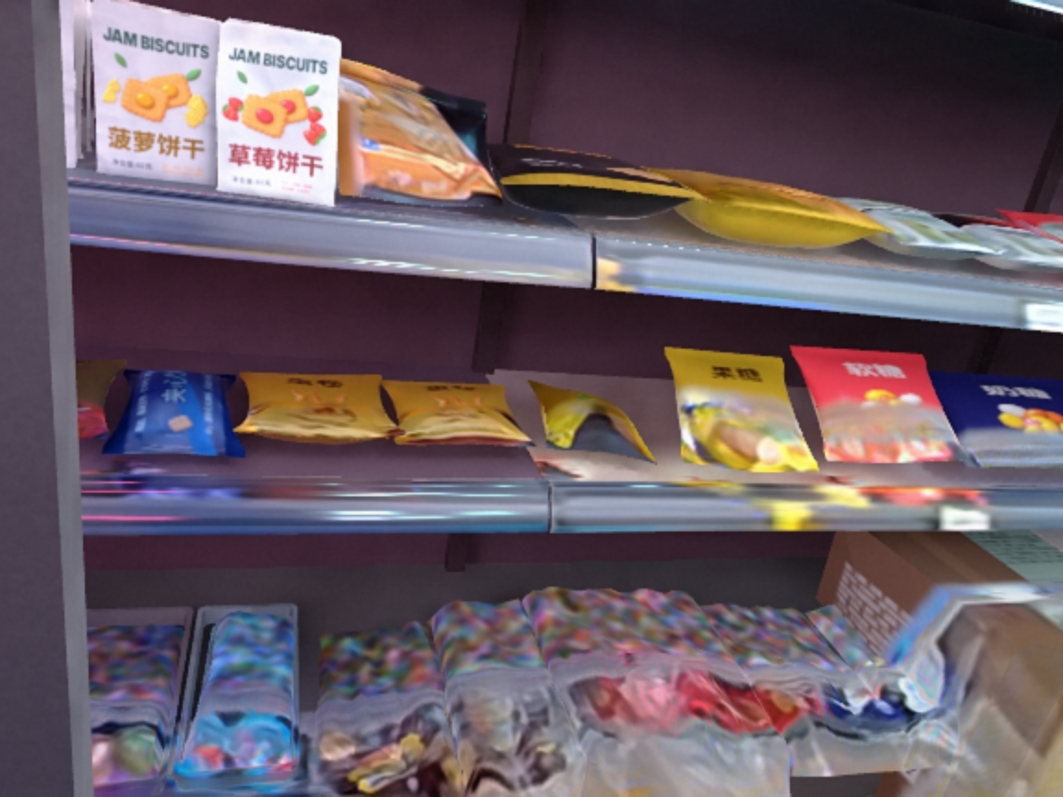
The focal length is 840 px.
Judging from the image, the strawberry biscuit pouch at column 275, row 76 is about 0.143 m long.
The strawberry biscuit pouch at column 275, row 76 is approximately 0.100 m in width.
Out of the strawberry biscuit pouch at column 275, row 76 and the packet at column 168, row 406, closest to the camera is the strawberry biscuit pouch.
